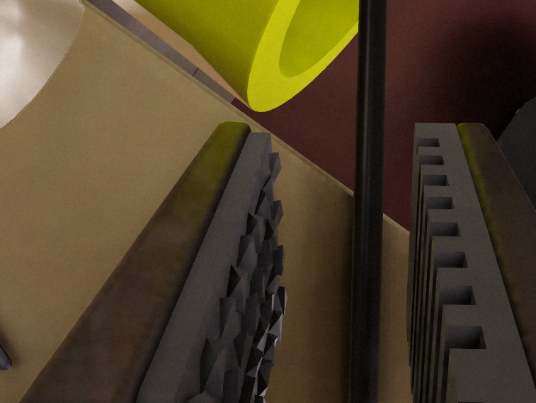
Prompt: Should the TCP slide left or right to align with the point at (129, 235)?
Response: Left.

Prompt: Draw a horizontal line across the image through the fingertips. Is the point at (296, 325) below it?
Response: Yes.

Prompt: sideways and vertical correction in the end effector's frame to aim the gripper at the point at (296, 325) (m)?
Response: 0.010 m to the left, then 0.035 m down.

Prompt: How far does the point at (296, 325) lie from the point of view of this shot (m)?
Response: 0.114 m.

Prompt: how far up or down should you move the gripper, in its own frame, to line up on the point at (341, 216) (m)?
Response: 0.019 m down.

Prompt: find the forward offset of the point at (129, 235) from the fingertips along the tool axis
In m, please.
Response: 0.035 m.

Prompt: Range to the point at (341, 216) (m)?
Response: 0.114 m.

